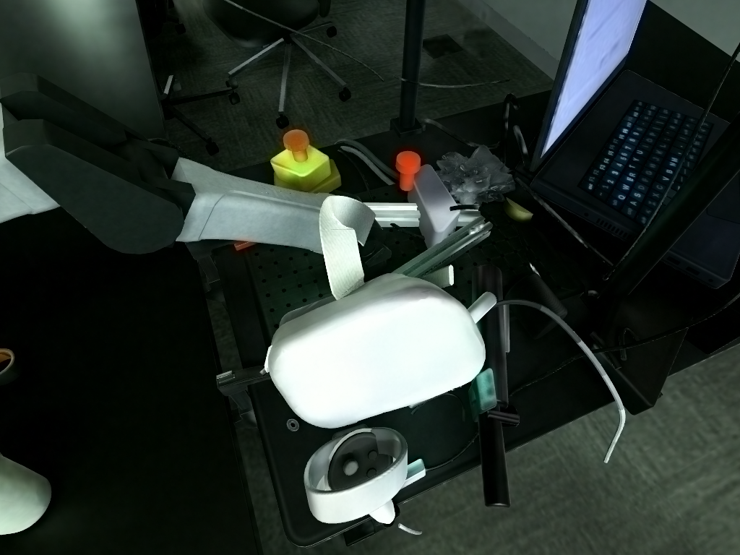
### What is the distance between the camera and the white vr headset near (384, 363)? A rough figure will do.
0.30 metres

### Could you figure out which of the white vr controller near (364, 478) and the point at (675, 546) is farther away?
The point at (675, 546)

### Length of the straight line joining the white vr headset near (384, 363) and the white vr controller near (364, 478)? A rough figure will do.
0.13 metres

### Please tell me the depth of the point at (81, 50) as seen from the camera. A rough figure will do.
1.06 metres

### What depth would a depth sensor at the camera report for the point at (565, 290)? A rough figure will do.
0.59 metres

